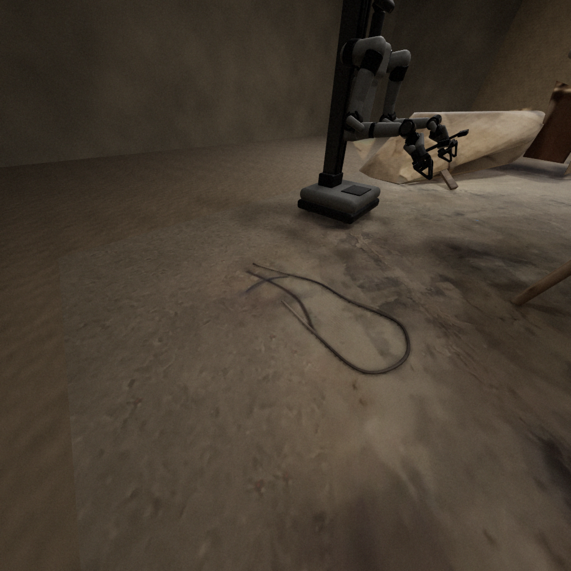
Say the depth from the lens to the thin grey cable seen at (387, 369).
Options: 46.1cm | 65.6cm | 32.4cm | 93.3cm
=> 65.6cm
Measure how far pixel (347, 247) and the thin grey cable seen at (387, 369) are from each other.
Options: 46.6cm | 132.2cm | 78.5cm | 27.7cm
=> 78.5cm
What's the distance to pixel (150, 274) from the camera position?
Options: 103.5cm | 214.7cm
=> 103.5cm
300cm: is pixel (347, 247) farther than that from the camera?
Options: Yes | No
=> No
